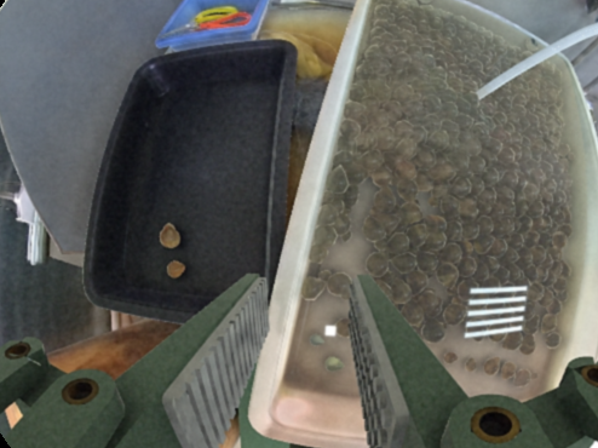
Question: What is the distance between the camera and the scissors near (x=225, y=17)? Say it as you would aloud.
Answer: thirty-six centimetres

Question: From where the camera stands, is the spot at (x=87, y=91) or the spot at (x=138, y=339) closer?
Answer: the spot at (x=87, y=91)

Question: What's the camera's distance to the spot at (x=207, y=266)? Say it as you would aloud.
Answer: twenty-nine centimetres

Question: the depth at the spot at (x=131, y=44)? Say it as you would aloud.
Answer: thirty centimetres

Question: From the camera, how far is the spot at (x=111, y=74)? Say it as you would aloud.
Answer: twenty-nine centimetres

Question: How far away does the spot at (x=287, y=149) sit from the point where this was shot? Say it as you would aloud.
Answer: twenty-five centimetres

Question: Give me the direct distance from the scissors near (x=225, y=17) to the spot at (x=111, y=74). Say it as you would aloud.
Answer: twenty-two centimetres

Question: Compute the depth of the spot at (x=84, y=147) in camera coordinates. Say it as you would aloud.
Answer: twenty-eight centimetres

